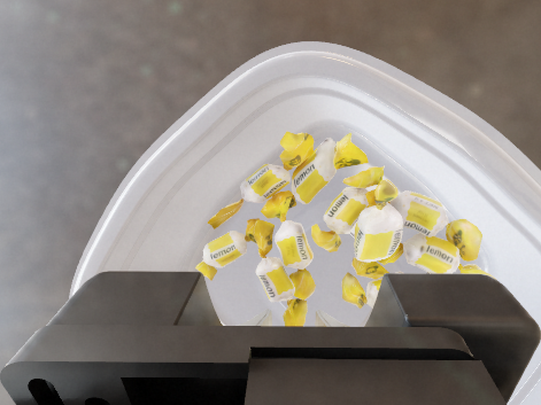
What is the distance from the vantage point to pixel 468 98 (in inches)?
5.30

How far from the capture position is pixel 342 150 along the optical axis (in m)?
0.13

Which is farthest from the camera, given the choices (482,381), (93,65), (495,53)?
(93,65)

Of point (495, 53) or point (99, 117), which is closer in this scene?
point (495, 53)

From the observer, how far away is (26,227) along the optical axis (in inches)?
7.65

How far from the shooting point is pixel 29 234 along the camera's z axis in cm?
19.5

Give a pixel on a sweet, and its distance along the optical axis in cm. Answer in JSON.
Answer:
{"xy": [275, 290], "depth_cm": 15.0}

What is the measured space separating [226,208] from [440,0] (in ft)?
0.49

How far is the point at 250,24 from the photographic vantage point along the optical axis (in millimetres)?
152

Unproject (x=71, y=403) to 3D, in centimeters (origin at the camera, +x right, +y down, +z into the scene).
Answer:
(-2.6, 2.6, 4.3)

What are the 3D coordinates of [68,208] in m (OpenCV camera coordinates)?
(-0.121, 0.002, 0.187)

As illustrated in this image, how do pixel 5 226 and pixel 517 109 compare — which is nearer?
pixel 517 109

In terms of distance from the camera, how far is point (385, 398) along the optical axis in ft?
0.11

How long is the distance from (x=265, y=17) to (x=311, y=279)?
0.465ft

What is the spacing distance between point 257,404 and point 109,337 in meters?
0.02

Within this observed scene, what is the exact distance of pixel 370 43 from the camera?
141mm

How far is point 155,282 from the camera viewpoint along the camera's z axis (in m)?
0.05

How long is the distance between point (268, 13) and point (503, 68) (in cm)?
12.3
